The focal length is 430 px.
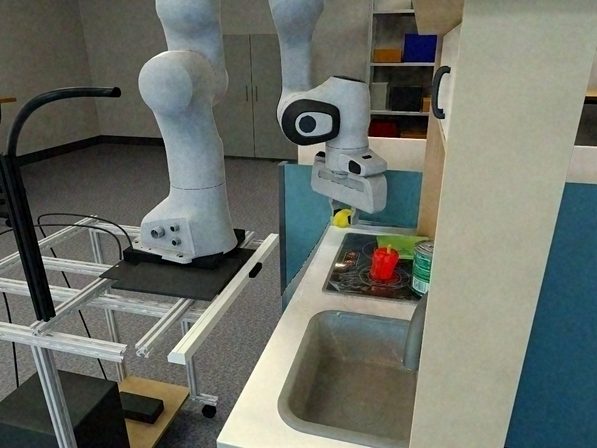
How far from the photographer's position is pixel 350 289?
758mm

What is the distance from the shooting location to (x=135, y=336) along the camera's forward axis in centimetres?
168.7

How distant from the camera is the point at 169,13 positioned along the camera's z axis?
2.371 ft

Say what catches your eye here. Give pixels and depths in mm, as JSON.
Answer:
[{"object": "red bell pepper", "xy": [389, 255], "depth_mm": 768}]

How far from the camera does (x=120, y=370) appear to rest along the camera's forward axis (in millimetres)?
1330

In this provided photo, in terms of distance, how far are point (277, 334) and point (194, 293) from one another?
0.202 metres

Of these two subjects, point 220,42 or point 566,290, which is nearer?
point 220,42

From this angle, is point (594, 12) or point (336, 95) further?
point (336, 95)

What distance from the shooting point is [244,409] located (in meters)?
0.508

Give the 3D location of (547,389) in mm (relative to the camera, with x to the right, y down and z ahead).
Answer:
(641, 427, 1106)

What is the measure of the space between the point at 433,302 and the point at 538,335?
881mm

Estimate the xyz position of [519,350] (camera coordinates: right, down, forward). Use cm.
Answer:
(17.8, 10.2, 34.8)

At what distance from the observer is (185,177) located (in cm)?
82.0

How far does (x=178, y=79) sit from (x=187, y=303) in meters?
0.376

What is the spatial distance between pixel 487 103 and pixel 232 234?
0.688 m

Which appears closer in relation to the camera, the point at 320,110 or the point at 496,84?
the point at 496,84

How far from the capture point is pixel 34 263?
666mm

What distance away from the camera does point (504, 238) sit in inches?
12.56
